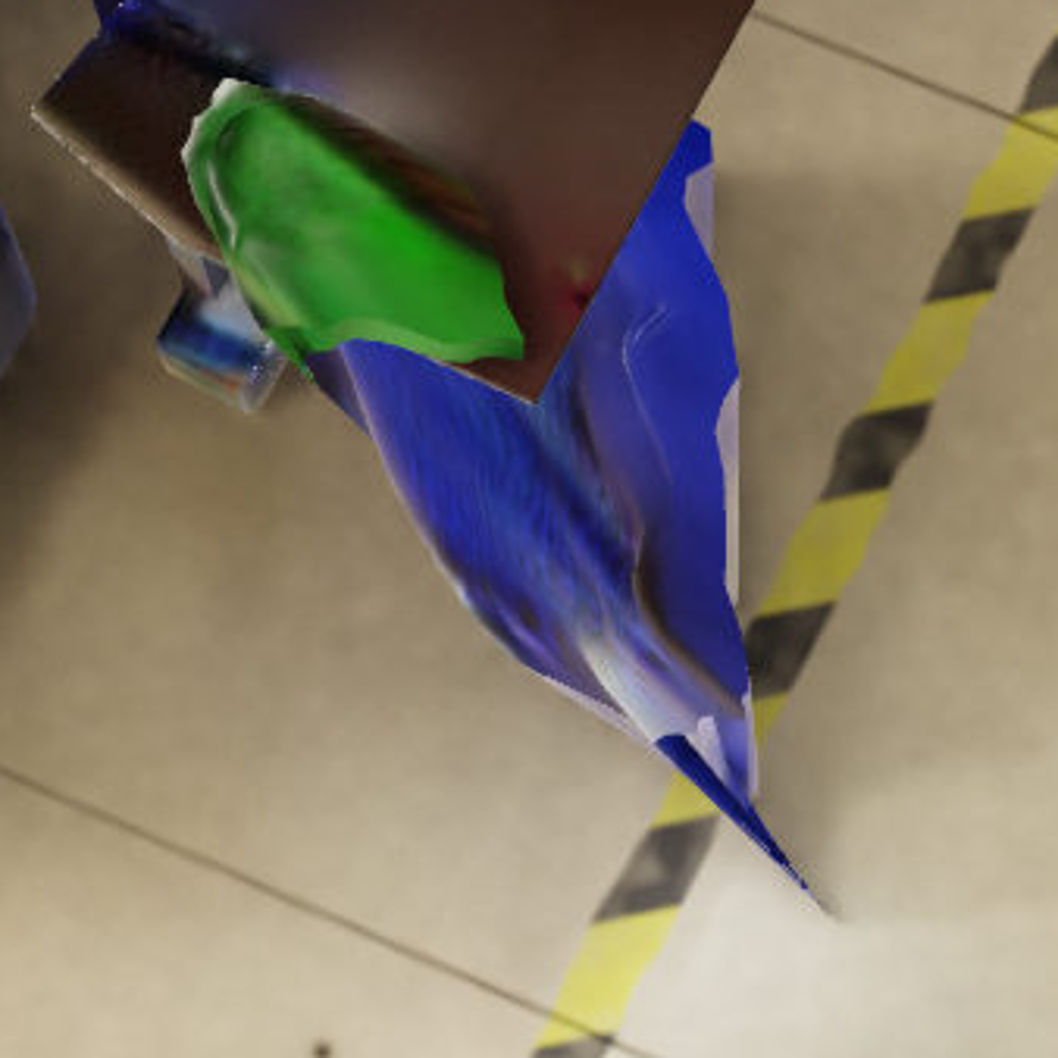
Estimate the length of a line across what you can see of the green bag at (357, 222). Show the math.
Actual span ≈ 14.3 cm
Edges: (225, 261), (472, 190)
Apparent span = sqrt((472 - 225)^2 + (261 - 190)^2) = 257 px
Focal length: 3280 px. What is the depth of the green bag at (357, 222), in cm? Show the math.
Depth = focal length * actual span / apparent span = 3280 * 14.3 / 257 = 182.5 cm
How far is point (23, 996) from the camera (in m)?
2.363
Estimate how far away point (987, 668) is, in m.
2.453
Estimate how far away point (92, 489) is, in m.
2.483
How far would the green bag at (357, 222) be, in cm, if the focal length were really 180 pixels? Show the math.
Depth = focal length * actual span / apparent span = 180 * 14.3 / 257 = 10.0 cm
